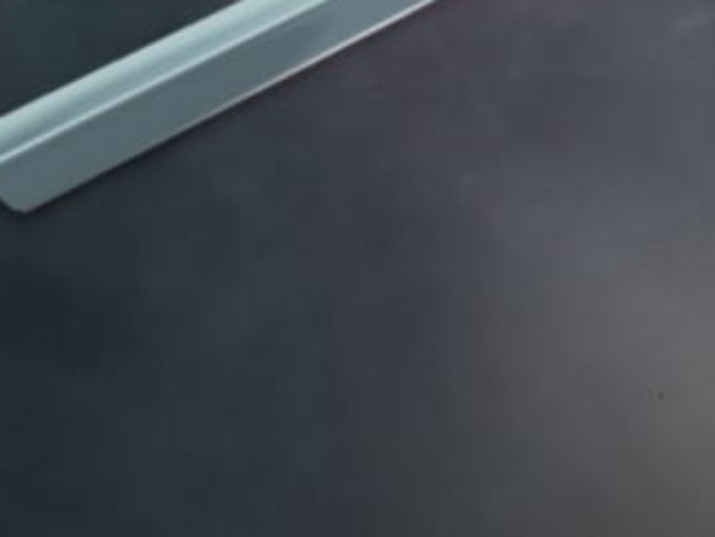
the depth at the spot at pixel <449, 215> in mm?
468 millimetres
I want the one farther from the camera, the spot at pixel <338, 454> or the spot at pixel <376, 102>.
The spot at pixel <376, 102>
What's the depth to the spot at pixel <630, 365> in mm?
436 millimetres
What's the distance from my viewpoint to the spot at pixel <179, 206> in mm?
470 millimetres
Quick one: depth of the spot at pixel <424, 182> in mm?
476 millimetres
